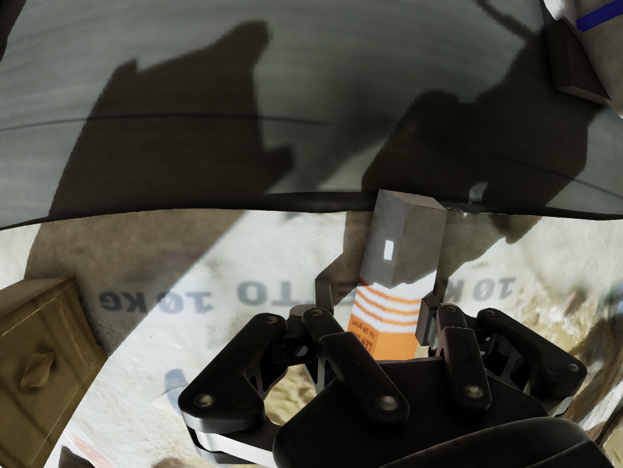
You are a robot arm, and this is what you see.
(1) how far away is pixel <180, 387> from the camera in this shot
Solution: Roughly 19 centimeters.
(2) how far away is pixel <454, 424> from the camera in this shot
Solution: Roughly 6 centimeters.
(3) how far away is pixel <463, 47> from the camera in this shot
Solution: Roughly 14 centimeters.
(4) how far away is pixel <146, 152> from the camera in this shot
Solution: Roughly 16 centimeters.
(5) how far away is pixel <527, 169> from the camera in this shot
Solution: Roughly 16 centimeters.
(6) how far away is pixel <489, 344> from the camera in this shot
Solution: Roughly 11 centimeters.
